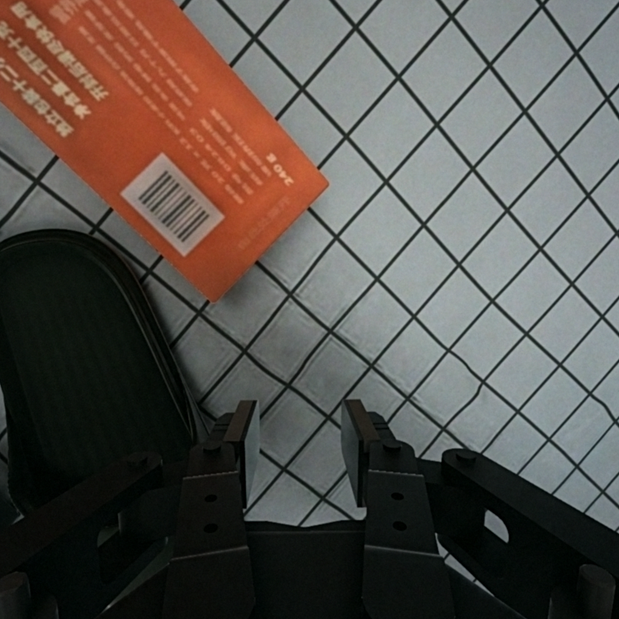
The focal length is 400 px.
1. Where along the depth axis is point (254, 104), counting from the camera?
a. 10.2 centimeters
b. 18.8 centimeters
b
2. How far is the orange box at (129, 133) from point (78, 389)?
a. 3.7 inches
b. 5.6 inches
b
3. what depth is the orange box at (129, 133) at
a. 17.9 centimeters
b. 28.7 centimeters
a
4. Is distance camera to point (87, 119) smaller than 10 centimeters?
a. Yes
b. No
b
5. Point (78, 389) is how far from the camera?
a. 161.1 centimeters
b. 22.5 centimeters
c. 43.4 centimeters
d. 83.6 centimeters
b
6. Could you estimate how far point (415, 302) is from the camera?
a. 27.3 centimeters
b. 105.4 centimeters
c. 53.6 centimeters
a
